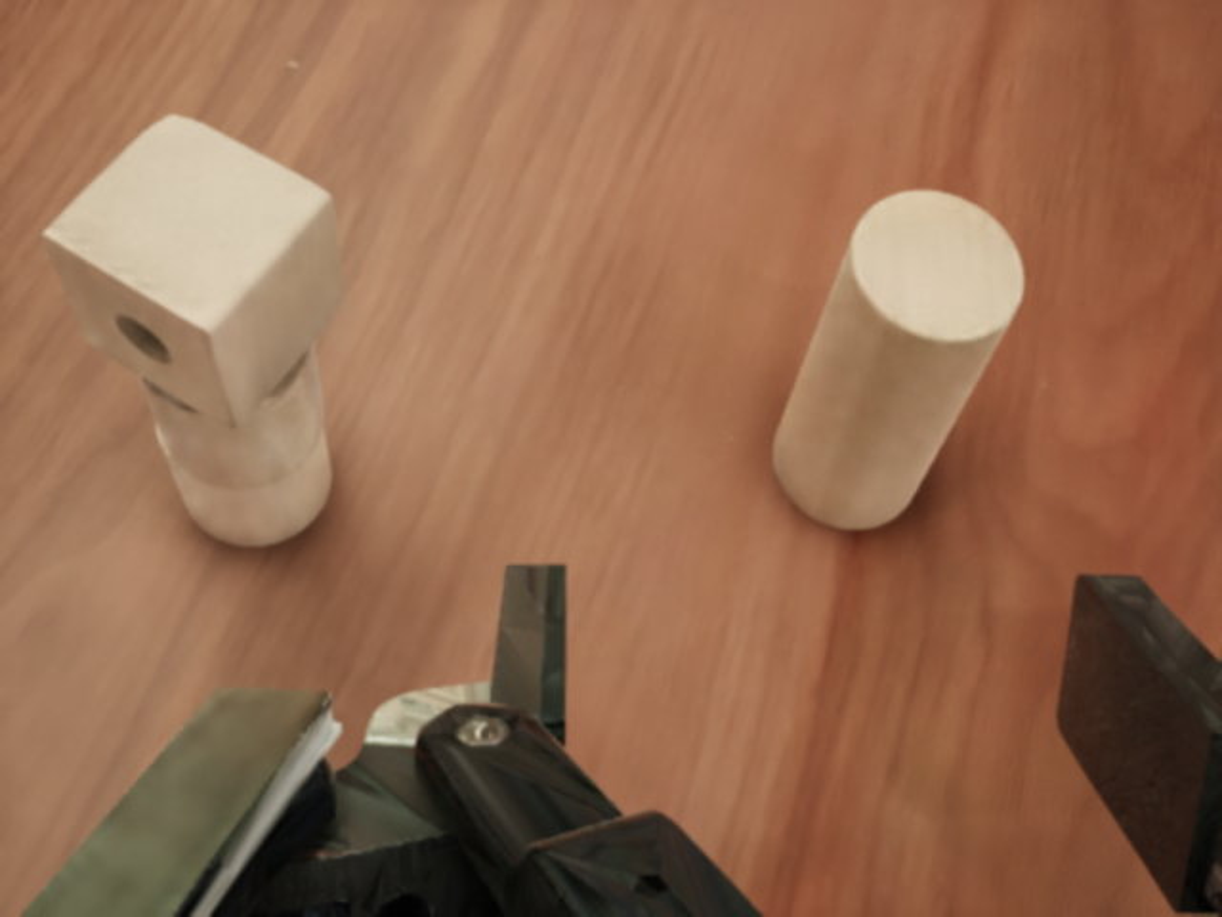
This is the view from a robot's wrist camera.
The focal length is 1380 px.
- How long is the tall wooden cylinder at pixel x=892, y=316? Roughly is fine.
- Approximately 7 centimeters
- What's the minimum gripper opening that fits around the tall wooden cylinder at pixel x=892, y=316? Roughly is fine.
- Approximately 3 centimeters
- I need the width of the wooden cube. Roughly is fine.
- Approximately 4 centimeters
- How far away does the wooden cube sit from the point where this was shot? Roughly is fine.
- Approximately 19 centimeters
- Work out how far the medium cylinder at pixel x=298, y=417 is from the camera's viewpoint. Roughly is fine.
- Approximately 23 centimeters
